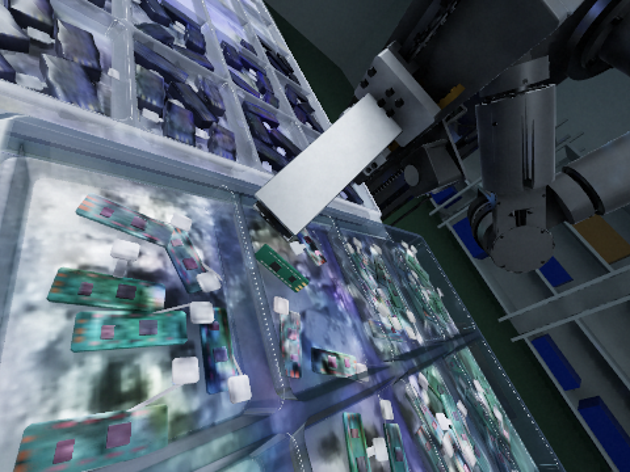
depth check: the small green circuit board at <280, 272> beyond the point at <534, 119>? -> No.
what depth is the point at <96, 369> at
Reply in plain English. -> Around 75 mm.
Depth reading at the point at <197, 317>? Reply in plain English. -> 93 mm, roughly.
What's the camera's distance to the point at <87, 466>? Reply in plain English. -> The point at <87, 466> sits about 63 mm away.
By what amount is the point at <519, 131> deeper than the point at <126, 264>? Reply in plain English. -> Around 171 mm deeper.
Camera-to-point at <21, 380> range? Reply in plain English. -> Close to 66 mm.
